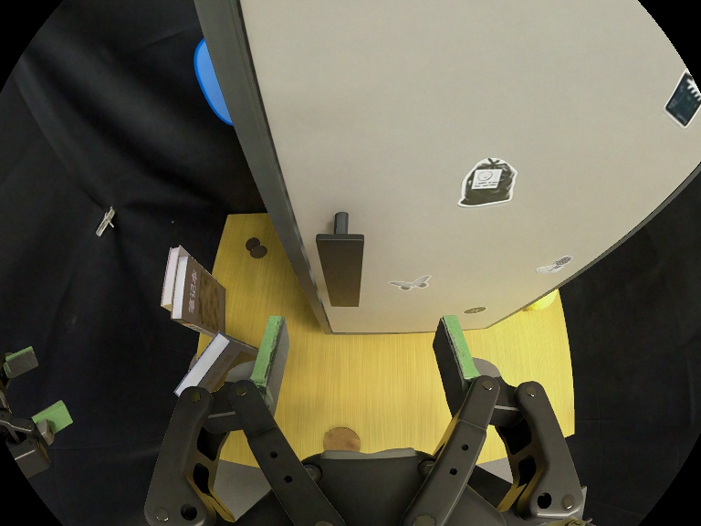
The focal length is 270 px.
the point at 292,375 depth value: 66.4 centimeters
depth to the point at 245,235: 85.9 centimeters
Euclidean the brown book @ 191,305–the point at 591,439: 186.0 centimeters
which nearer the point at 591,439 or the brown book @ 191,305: the brown book @ 191,305
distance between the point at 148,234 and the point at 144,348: 51.4 centimeters
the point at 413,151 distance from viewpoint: 13.9 centimeters
